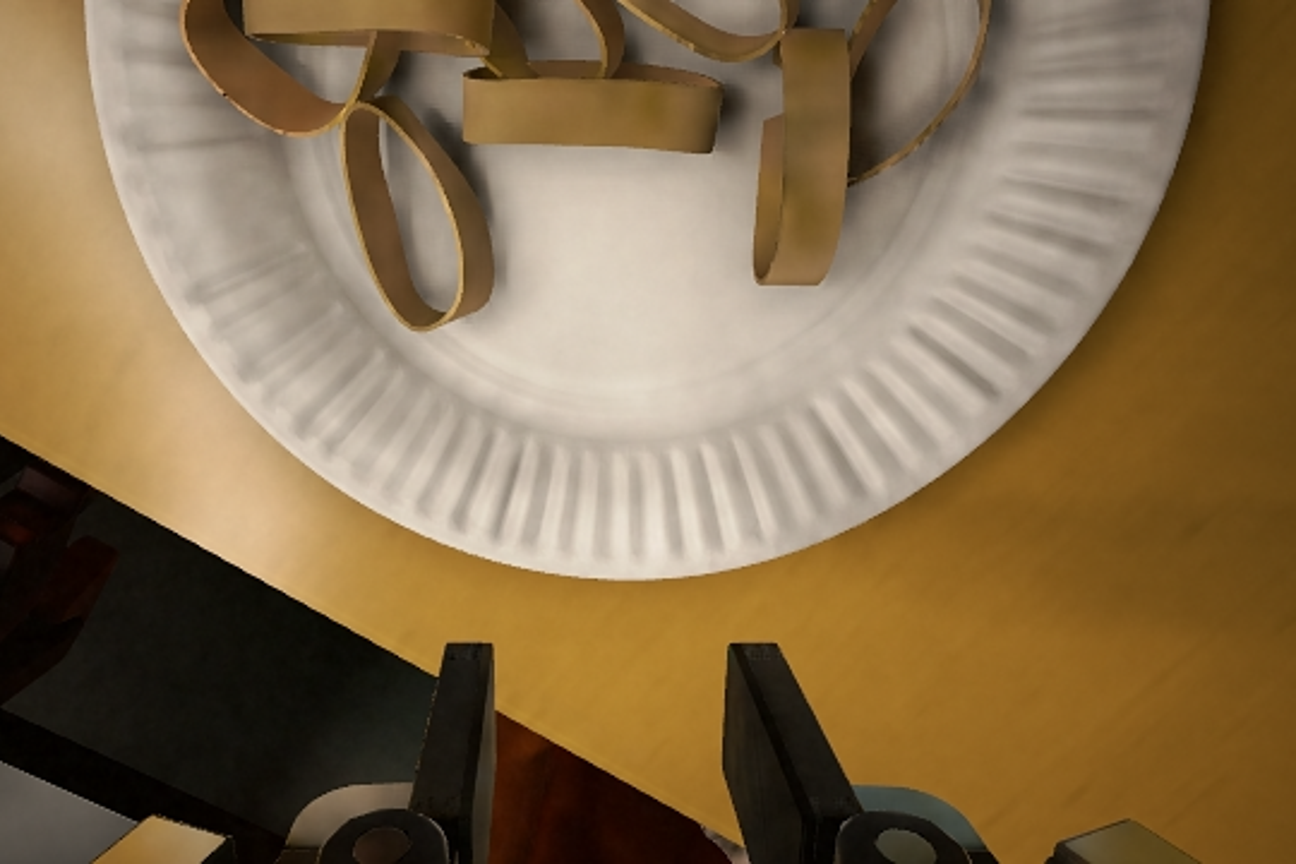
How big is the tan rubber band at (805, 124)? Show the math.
Physical span ~ 5.2 cm
Edge pixels: (794, 285), (813, 29)
Span in pixels = sqrt((813 - 794)**2 + (285 - 29)**2) = 257 px
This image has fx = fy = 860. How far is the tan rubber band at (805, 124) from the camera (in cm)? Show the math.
Distance from the camera = focal length * physical span / span in pixels = 860 * 5.2 / 257 = 17.4 cm
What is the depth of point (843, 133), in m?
0.17
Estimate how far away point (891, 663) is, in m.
0.25
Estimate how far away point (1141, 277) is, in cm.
20.7
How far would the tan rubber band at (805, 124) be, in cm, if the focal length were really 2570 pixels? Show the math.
Distance from the camera = focal length * physical span / span in pixels = 2570 * 5.2 / 257 = 52.0 cm
